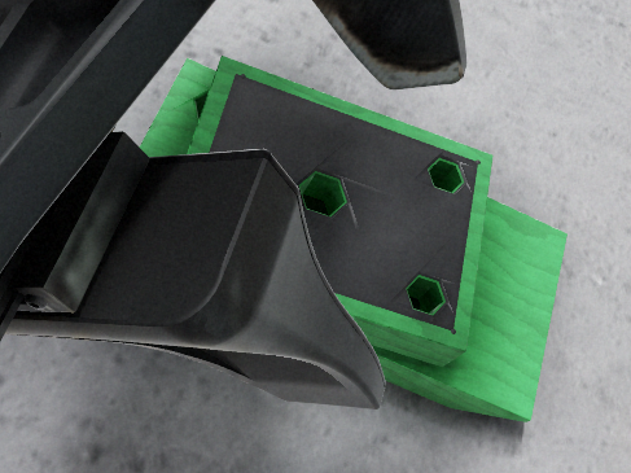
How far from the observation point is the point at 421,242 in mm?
215

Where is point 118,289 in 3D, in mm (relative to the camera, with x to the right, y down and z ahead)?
(-23, 6, 104)

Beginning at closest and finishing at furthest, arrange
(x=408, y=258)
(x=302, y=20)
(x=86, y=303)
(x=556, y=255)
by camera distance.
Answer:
(x=86, y=303)
(x=408, y=258)
(x=556, y=255)
(x=302, y=20)

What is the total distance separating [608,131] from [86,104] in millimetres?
227

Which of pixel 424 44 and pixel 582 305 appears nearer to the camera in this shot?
pixel 424 44

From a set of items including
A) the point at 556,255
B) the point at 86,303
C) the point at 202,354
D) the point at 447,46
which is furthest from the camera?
the point at 556,255

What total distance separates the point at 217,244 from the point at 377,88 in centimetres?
17.3

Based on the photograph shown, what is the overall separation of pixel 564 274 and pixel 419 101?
6.7 centimetres

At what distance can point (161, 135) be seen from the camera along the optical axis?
222mm

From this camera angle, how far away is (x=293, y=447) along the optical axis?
0.710 ft

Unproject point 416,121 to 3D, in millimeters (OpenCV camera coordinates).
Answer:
(30, -35, 265)

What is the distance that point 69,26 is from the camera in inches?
4.27

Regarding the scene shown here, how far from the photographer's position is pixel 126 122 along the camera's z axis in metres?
0.237

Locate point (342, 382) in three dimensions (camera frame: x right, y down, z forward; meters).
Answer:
(0.005, 0.024, 0.149)

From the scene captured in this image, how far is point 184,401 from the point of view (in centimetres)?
21.3

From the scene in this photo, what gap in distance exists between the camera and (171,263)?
0.103 m

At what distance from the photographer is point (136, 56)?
0.317 ft

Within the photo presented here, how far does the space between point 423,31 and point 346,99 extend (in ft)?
0.240

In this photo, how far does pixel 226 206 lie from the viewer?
10.4cm

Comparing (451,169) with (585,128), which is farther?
(585,128)

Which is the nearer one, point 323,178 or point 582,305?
point 323,178

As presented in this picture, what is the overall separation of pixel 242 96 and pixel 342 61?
2.29 inches

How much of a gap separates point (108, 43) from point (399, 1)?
103 mm
